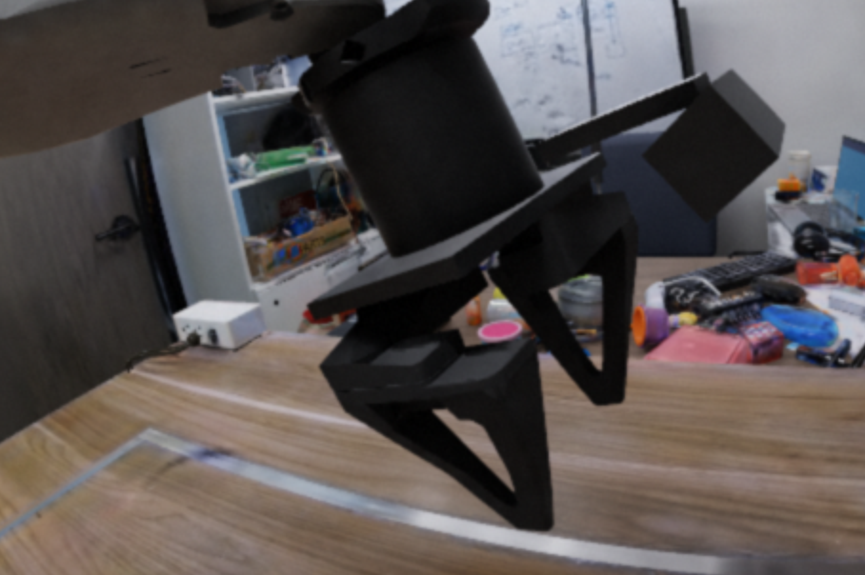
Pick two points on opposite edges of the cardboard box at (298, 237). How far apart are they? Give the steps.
Physical span: about 19.6 cm
Opposite edges: (289, 217), (310, 264)
Span in pixels = sqrt((310 - 289)^2 + (264 - 217)^2) = 51 px
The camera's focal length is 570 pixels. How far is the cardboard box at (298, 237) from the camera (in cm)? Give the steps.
Depth = focal length * physical span / span in pixels = 570 * 19.6 / 51 = 219.1 cm
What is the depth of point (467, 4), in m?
0.15
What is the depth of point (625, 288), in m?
0.21
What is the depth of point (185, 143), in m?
1.80
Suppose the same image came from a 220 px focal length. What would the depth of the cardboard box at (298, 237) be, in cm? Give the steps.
Depth = focal length * physical span / span in pixels = 220 * 19.6 / 51 = 84.5 cm
